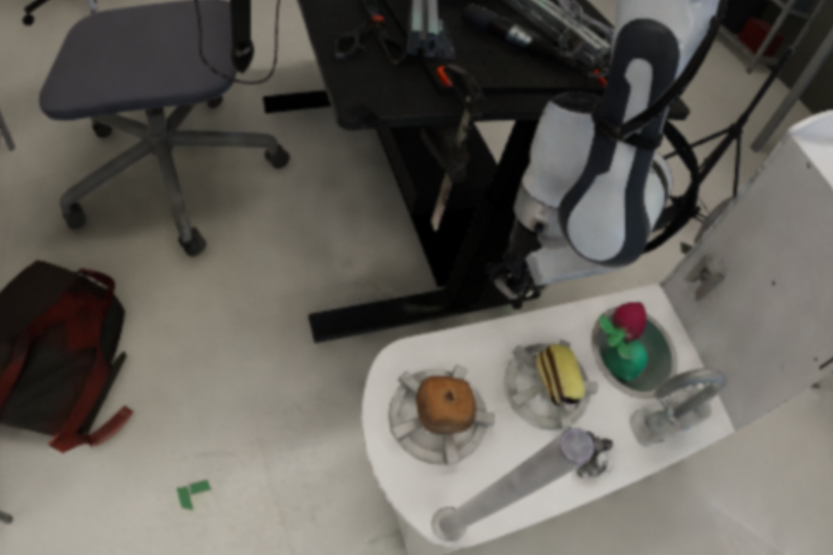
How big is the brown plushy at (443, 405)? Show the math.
Actual size ≈ 7.1 cm
Opposite edges: (416, 405), (475, 405)
Apparent size = 475 − 416 = 59 px
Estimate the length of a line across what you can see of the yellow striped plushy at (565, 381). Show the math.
Actual size ≈ 8.5 cm
Opposite edges: (547, 347), (576, 403)
Apparent size = √((576 − 547)² + (403 − 347)²) = 63 px
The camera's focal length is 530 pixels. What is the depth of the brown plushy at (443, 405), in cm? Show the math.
Distance from the camera = focal length × actual size / apparent size = 530 × 7.1 / 59 = 63.8 cm
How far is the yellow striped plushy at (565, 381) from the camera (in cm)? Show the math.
Distance from the camera = focal length × actual size / apparent size = 530 × 8.5 / 63 = 71.5 cm
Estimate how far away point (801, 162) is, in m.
0.55
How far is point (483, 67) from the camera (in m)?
0.69
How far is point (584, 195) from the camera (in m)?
0.49
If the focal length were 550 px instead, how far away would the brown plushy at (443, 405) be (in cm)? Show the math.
Distance from the camera = focal length × actual size / apparent size = 550 × 7.1 / 59 = 66.2 cm
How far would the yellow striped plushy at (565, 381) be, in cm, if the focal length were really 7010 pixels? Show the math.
Distance from the camera = focal length × actual size / apparent size = 7010 × 8.5 / 63 = 945.8 cm
